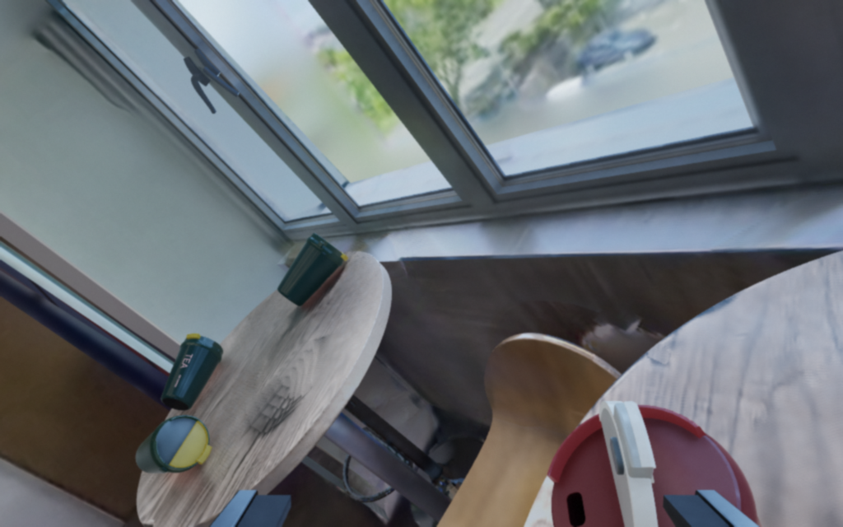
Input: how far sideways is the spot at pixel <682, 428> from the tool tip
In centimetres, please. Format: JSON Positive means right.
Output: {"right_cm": 10.9}
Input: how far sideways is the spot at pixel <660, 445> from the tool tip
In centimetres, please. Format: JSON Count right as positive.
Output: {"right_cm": 9.9}
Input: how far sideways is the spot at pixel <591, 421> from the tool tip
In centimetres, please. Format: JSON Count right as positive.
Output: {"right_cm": 7.5}
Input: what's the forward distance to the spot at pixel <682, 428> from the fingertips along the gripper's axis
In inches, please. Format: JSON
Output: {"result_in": 4.1}
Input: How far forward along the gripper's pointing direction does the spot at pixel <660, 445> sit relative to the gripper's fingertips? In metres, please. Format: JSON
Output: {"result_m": 0.104}
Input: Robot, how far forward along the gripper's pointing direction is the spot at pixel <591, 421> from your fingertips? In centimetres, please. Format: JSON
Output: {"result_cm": 12.7}
